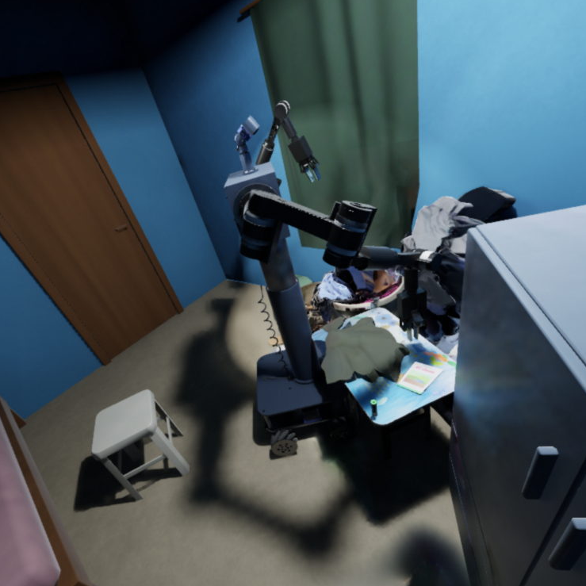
1. Between pixel x=538, y=298 and the light grey cloth at pixel x=424, y=231, which is further from where the shot was taken?
The light grey cloth at pixel x=424, y=231
2. How far away from the viewer does pixel x=134, y=522 sit?
Around 4.5 ft
3. How far is pixel x=260, y=397 from me, looking through this camera?
Around 5.2 ft
4. what depth is pixel x=281, y=175 at
Around 8.1 ft
5. Give me the depth of pixel x=377, y=347.
Around 4.0 ft
6. Give me the range from the camera to pixel x=143, y=478.
Around 5.2 ft
